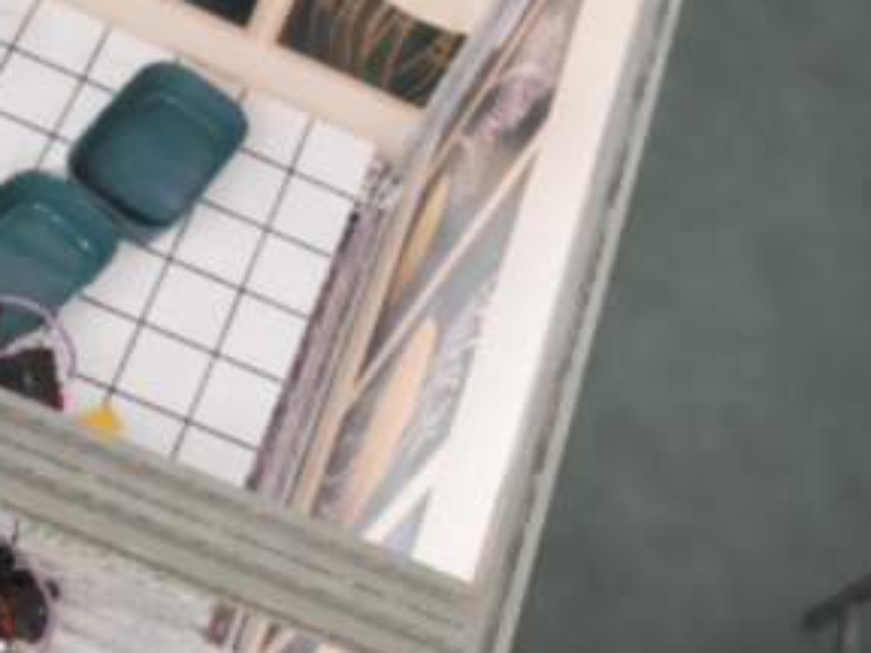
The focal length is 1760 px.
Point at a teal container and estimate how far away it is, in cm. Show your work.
Pixel: (195, 131)
Edges: (105, 106), (205, 193)
Apparent span = sqrt((205 - 105)^2 + (193 - 106)^2) = 133 px
True span: about 17.0 cm
Depth = focal length * true span / apparent span = 1760 * 17.0 / 133 = 225.0 cm
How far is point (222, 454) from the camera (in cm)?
213.6
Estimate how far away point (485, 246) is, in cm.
164.8
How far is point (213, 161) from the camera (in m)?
2.329
